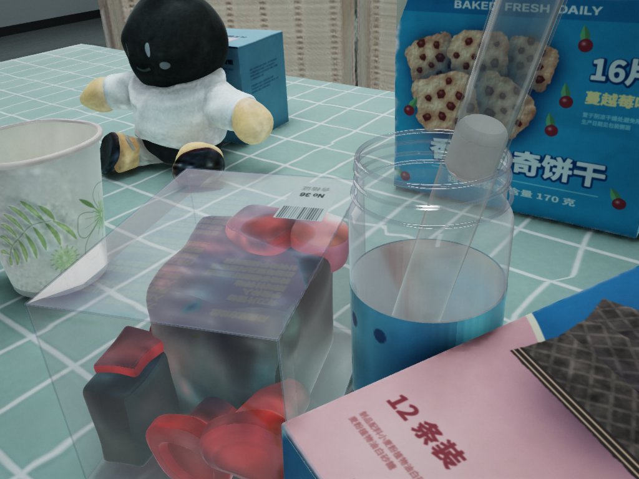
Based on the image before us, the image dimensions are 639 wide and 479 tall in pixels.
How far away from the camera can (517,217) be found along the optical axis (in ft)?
1.296

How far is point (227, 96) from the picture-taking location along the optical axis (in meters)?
0.462

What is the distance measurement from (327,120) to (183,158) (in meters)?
0.179

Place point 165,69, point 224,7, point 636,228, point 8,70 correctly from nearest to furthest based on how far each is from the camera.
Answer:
point 636,228 → point 165,69 → point 8,70 → point 224,7

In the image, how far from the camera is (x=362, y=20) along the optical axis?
1100mm

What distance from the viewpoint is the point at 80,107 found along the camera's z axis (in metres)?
0.670

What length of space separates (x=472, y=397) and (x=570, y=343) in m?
0.045

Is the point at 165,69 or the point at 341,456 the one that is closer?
the point at 341,456

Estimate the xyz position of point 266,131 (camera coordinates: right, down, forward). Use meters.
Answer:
(-0.040, -0.081, 0.459)

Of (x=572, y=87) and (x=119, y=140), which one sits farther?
(x=119, y=140)

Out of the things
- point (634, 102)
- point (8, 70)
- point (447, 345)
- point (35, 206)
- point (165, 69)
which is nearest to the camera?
point (447, 345)

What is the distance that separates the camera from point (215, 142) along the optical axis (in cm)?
48.3

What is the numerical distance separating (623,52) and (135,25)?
0.329 m

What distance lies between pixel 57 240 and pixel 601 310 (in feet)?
0.857

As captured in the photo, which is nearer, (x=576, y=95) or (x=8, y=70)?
(x=576, y=95)

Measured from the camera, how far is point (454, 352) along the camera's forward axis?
0.206 m

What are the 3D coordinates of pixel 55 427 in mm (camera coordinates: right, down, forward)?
(-110, 78, 255)

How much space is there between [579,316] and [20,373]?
9.61 inches

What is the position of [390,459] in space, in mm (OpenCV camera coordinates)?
(20, 61, 168)

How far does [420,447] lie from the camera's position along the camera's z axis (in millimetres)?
172

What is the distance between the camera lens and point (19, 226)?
0.312 meters

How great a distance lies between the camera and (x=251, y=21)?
114.7 cm

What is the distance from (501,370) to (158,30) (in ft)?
1.179
